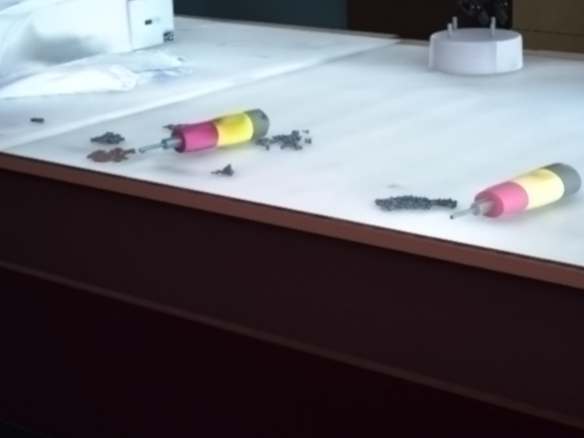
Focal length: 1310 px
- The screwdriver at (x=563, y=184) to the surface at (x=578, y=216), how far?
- 0.05 m
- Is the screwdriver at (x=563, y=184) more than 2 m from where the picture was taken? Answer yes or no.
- No
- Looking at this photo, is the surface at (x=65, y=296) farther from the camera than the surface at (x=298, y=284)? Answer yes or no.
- Yes
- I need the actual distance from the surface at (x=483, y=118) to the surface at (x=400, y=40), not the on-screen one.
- 0.72 m
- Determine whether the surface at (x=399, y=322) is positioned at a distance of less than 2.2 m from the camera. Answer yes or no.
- Yes
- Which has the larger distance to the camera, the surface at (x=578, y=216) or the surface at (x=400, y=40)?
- The surface at (x=400, y=40)
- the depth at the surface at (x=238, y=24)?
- 2.75 m
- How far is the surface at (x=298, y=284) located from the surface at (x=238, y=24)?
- 1.36 m
